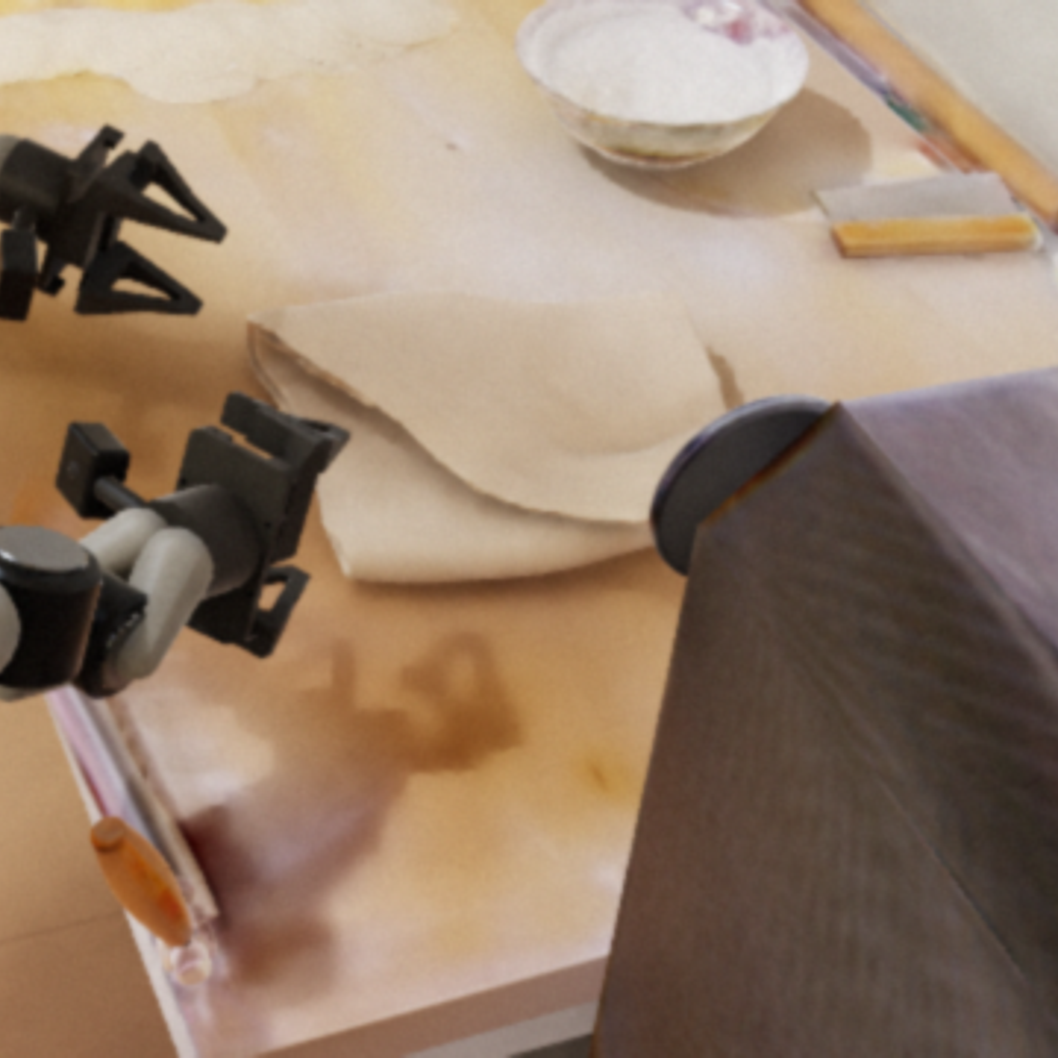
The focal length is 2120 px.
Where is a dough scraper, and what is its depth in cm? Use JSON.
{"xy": [903, 224], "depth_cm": 155.8}
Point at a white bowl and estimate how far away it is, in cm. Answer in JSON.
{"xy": [618, 130], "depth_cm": 156.6}
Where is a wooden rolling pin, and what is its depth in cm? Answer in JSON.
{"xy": [1018, 180], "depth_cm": 165.6}
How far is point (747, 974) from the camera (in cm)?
89.2
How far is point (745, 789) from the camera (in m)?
0.87
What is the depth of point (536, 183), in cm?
162.5
